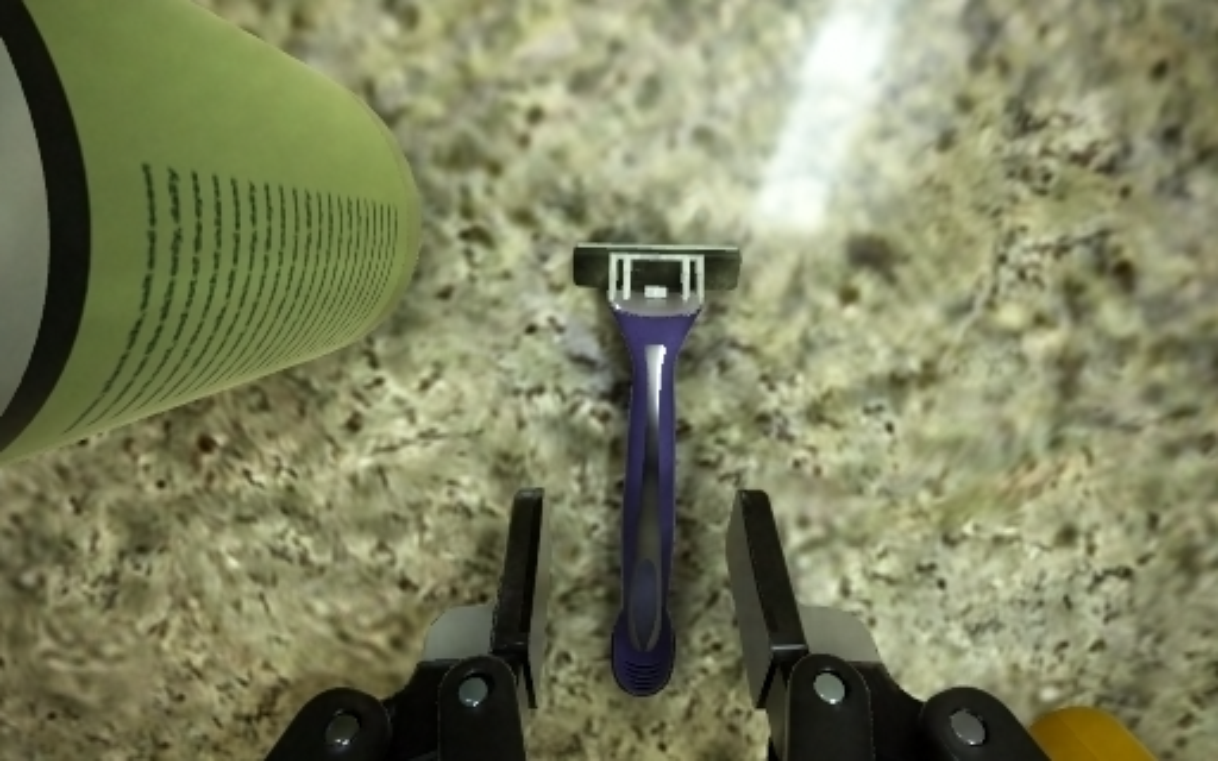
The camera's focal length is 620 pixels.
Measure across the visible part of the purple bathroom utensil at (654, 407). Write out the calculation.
Real span ≈ 12.0 cm
Edges: (649, 696), (657, 245)
Span in the image = √((657 - 649)² + (696 - 245)²) = 451 px
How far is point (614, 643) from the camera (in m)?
0.17
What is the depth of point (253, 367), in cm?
10.4
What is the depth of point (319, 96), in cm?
11.1
